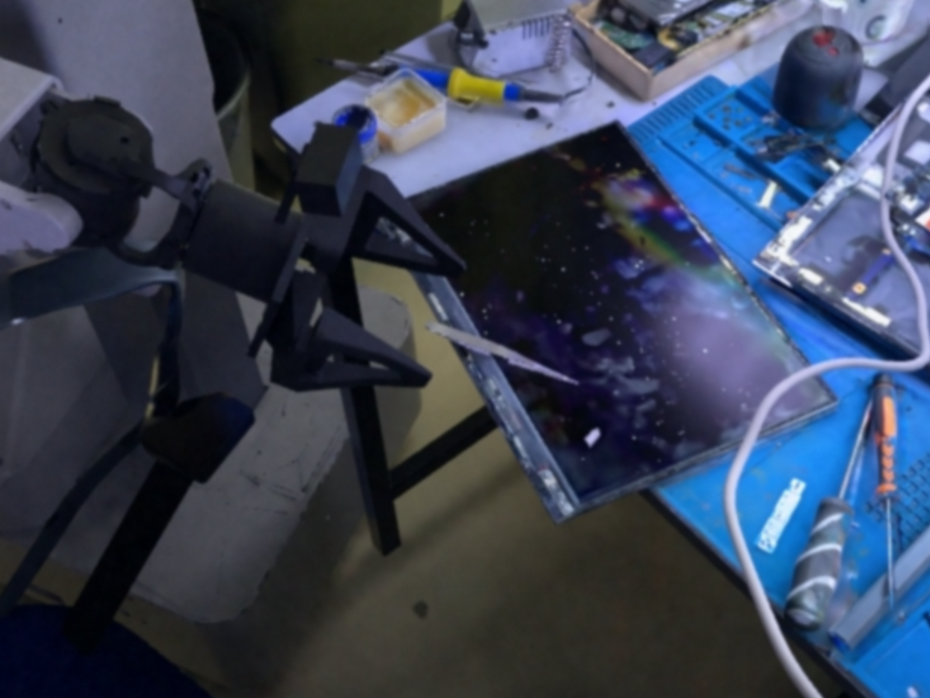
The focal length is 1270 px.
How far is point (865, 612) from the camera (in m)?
0.76
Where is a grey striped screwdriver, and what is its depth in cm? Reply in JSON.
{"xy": [810, 566], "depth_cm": 77.1}
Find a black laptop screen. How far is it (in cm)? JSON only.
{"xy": [585, 264], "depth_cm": 94.8}
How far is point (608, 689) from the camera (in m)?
1.55
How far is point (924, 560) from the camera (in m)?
0.78
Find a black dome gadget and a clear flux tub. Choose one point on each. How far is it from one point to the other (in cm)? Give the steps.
Black dome gadget: at (819, 103), depth ≈ 98.9 cm
Clear flux tub: at (416, 100), depth ≈ 106.5 cm
Offset in the image plane ≈ 31.2 cm
Depth offset = 106.5 − 98.9 = 7.6 cm
Straight-line distance = √(offset in the image plane² + depth offset²) = √(31.2² + 7.6²) = 32.1 cm
